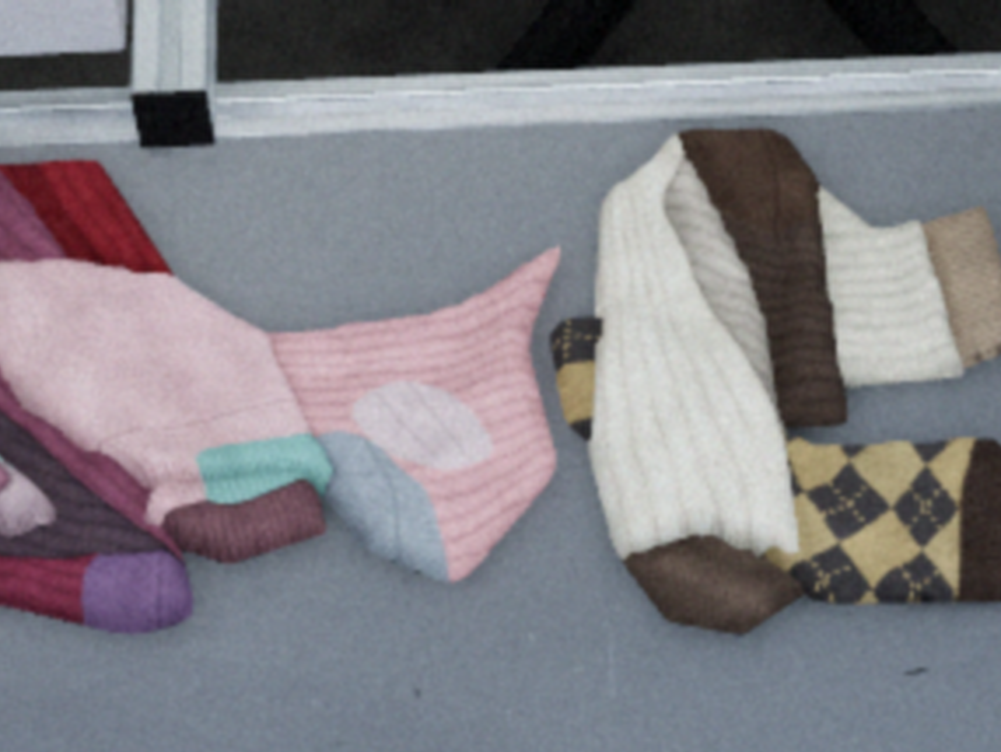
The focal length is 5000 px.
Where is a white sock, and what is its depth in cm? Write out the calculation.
Position in the image: (684, 445)
Endpoints: (595, 407), (773, 374)
Span in pixels = √((773 − 595)² + (407 − 374)²) = 181 px
Actual span ≈ 7.1 cm
Depth = focal length × actual span ÷ span in pixels = 5000 × 7.1 ÷ 181 = 196.1 cm
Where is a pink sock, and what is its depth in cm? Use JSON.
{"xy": [404, 452], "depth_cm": 193.1}
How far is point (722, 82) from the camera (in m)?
2.053
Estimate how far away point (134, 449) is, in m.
1.911
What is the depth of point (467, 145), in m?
2.029
